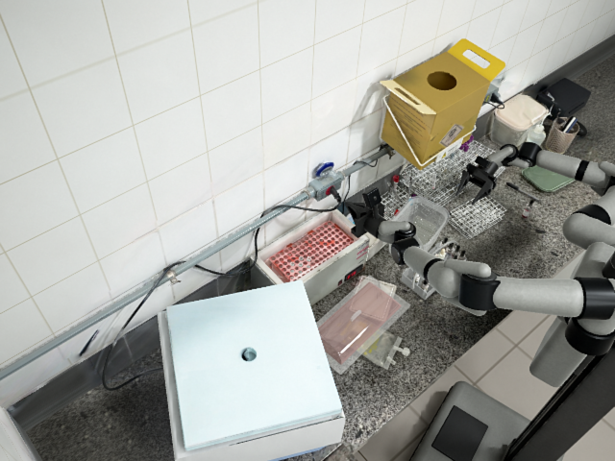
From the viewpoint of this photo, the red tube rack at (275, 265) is 1.73 m away.
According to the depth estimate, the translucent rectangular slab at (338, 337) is 1.69 m from the camera.
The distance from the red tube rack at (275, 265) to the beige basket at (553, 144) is 1.27 m.
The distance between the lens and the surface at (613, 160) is 2.29 m.
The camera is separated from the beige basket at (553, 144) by 2.28 m.
